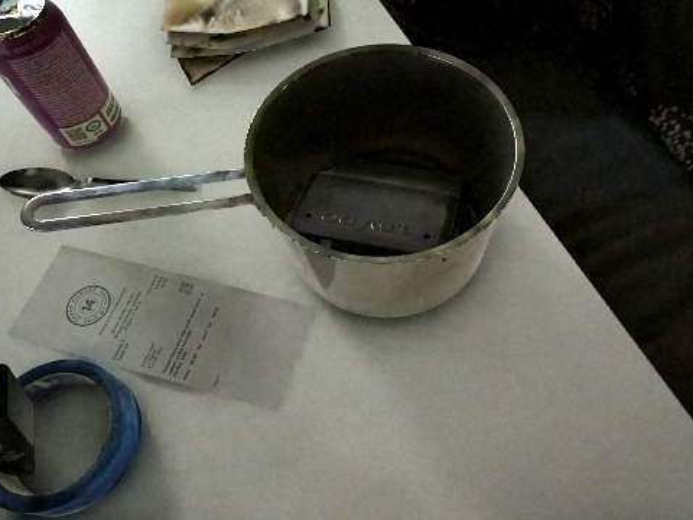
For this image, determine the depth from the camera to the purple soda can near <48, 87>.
43.4 cm
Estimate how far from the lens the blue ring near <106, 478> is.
34.5 cm
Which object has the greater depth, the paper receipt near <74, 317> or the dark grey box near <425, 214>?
The paper receipt
